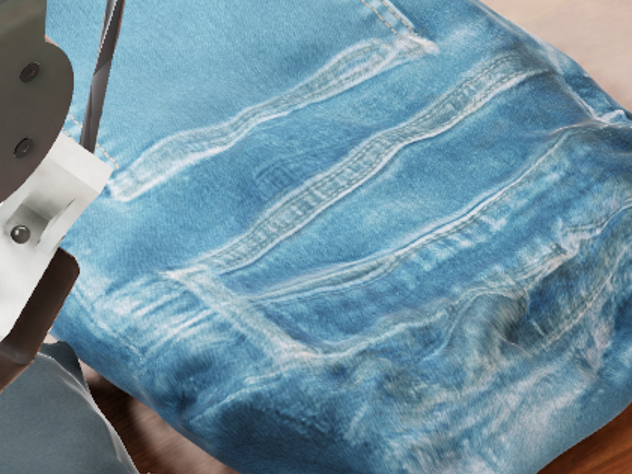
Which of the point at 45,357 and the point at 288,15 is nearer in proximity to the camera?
the point at 45,357

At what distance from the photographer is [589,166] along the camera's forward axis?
0.95 m

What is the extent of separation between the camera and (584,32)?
1087 mm

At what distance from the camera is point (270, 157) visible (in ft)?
3.11

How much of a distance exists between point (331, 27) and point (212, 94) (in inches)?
2.14

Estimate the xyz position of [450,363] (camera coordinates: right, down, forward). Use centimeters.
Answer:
(4.5, 4.2, 88.8)

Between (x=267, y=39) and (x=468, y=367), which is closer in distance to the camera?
(x=468, y=367)

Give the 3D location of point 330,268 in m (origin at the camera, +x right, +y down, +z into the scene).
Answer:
(0.005, 0.011, 0.926)

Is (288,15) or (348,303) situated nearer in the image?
(348,303)

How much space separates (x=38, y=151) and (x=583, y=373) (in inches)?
12.62

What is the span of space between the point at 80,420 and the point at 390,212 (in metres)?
0.14

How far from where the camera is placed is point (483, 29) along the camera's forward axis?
1.00m

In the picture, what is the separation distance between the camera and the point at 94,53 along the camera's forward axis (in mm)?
992

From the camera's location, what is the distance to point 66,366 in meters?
0.90

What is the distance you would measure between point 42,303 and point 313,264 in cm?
21.6

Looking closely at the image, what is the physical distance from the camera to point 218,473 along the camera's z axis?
90.8 cm

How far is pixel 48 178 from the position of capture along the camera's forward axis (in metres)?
0.72
